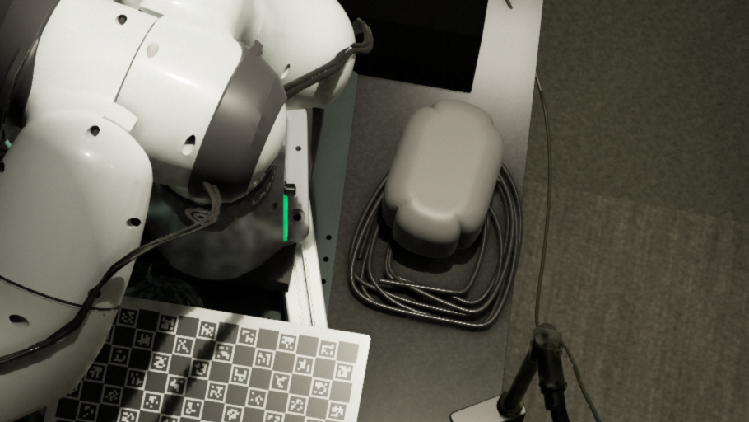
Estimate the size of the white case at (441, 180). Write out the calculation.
Physical span: about 16.5 cm
Opposite edges: (417, 253), (468, 103)
Span in pixels = sqrt((468 - 417)^2 + (253 - 103)^2) = 158 px
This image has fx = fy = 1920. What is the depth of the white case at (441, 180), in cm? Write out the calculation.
Distance = focal length * physical span / span in pixels = 1920 * 16.5 / 158 = 200.5 cm
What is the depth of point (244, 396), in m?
1.88
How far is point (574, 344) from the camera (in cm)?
282.2
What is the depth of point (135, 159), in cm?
123.1
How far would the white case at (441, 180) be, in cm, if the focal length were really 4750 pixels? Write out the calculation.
Distance = focal length * physical span / span in pixels = 4750 * 16.5 / 158 = 496.0 cm
